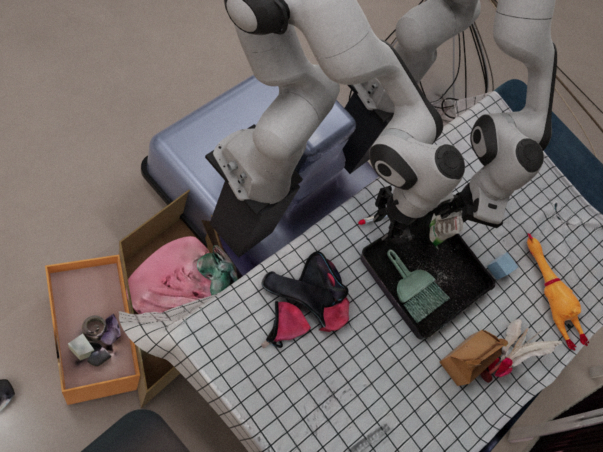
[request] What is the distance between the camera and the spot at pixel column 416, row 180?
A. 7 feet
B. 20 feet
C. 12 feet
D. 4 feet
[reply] D. 4 feet
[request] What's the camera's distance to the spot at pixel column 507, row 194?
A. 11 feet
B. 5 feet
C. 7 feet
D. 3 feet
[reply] B. 5 feet
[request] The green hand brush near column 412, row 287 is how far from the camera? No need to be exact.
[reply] 5 feet
